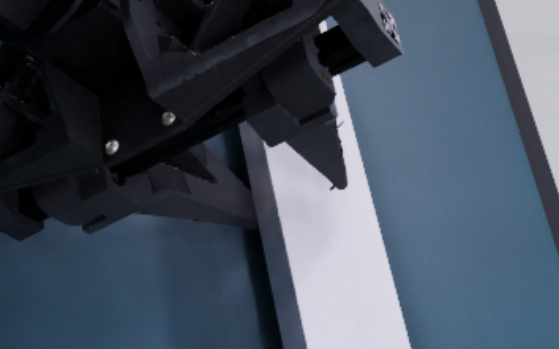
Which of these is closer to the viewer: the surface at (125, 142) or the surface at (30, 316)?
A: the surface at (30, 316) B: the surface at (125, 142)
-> B
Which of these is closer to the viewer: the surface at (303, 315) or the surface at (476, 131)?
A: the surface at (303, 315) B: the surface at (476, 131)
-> A
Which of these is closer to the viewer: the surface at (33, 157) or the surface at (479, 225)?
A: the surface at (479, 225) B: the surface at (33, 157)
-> B
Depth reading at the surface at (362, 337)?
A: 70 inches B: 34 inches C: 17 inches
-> C
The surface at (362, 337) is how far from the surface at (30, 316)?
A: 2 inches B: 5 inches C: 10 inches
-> B
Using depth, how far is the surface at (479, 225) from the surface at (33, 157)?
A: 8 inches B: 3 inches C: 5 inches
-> A
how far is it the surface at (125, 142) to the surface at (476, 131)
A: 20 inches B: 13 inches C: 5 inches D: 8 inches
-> D
